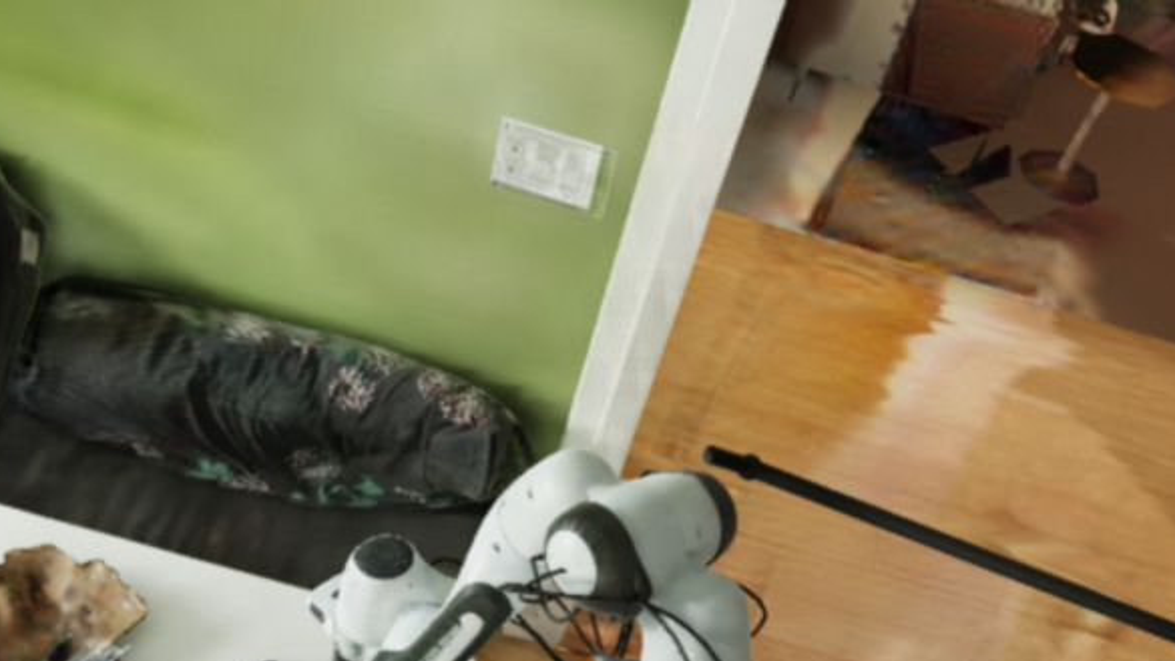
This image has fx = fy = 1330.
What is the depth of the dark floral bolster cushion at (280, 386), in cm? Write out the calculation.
Physical size ≈ 30.1 cm
Endpoints: (253, 493), (297, 326)
Size in pixels = √((297 - 253)² + (493 - 326)²) = 173 px
Distance = focal length × physical size / size in pixels = 1330 × 30.1 / 173 = 231.4 cm
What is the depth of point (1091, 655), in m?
3.140
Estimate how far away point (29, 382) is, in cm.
232.0
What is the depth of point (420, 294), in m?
2.271
